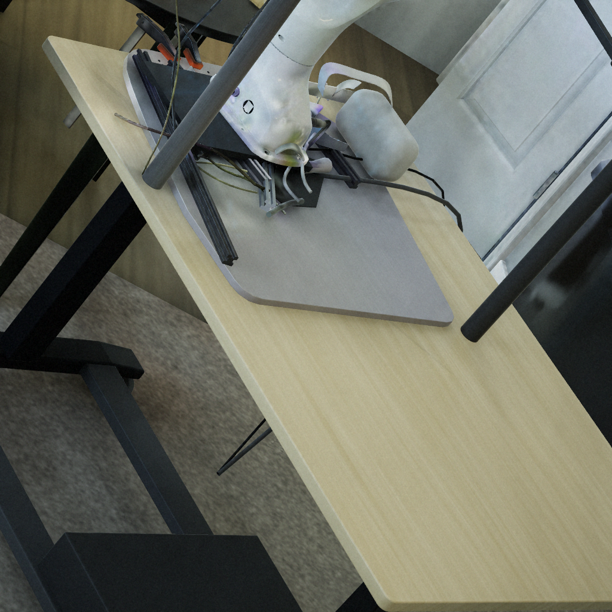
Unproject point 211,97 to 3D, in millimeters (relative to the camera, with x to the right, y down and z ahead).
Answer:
(-147, -324, 3845)

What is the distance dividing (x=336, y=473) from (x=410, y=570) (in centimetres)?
18.5

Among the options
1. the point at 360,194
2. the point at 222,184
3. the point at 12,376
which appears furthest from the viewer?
the point at 12,376

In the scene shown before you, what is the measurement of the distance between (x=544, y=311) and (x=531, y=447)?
1.364m

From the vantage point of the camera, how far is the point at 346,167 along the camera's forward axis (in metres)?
4.350

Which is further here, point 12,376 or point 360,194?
point 12,376

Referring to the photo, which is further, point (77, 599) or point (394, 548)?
point (77, 599)

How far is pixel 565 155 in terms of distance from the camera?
6.160 meters

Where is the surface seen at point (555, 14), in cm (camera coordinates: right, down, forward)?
(62.6, -73.2, 621.1)

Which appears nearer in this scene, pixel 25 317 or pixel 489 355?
pixel 489 355

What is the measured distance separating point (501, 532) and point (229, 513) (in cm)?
107.3

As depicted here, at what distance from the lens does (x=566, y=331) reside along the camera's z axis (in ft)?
17.463

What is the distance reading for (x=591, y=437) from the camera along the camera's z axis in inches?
167.46

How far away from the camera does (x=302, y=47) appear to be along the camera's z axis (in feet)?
13.595

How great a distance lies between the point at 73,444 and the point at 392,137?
0.849 metres

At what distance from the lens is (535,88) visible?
6237mm

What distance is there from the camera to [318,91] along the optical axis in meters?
4.466

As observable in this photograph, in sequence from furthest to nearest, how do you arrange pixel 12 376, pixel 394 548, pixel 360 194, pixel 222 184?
pixel 12 376
pixel 360 194
pixel 222 184
pixel 394 548

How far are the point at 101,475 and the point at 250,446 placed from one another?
11.53 inches

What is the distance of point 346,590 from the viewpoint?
4.851 meters

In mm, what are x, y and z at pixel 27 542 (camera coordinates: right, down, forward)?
(-471, 400, 4182)

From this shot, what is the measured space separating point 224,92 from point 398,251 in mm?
578

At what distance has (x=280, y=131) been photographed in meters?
4.156
